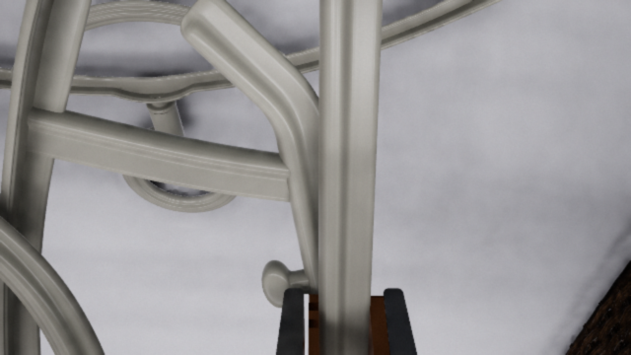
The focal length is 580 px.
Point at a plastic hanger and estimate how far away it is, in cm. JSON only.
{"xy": [357, 75], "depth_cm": 9.8}
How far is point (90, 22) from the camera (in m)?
0.231
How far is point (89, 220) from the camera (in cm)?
33.8
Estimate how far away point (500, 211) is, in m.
0.338
